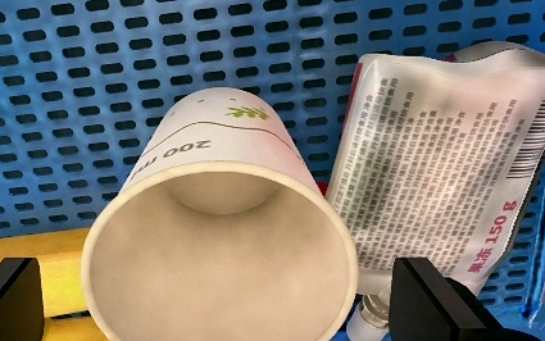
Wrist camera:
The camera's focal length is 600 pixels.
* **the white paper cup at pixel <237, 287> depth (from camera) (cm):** 20
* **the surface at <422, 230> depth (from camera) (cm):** 22
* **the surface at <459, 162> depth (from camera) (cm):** 20
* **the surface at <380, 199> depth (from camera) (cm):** 21
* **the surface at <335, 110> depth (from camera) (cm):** 22
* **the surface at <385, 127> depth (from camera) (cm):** 19
